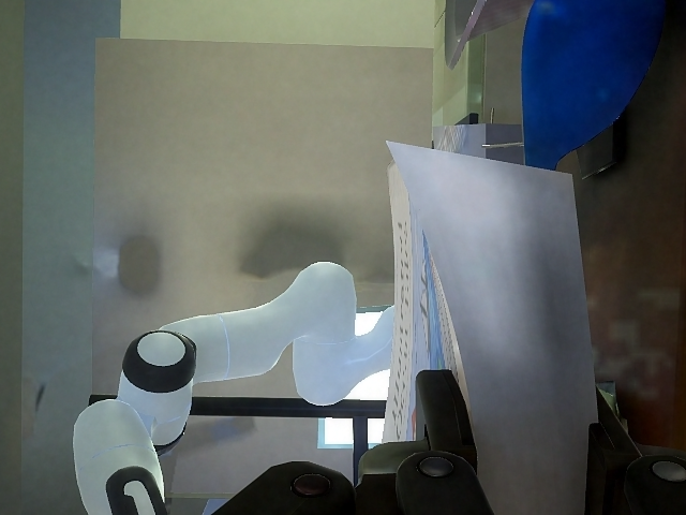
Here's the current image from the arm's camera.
Prompt: What depth does the camera see the spot at pixel (519, 4) at?
Response: 511 millimetres

Prompt: For the log: distance between the spot at pixel (582, 236) and the spot at pixel (397, 195)?
Response: 209 millimetres

Prompt: What's the z-distance of the spot at pixel (681, 361) from the camera?
Response: 341 millimetres

Prompt: Estimate the camera's range to the spot at pixel (397, 195).
Response: 303 millimetres

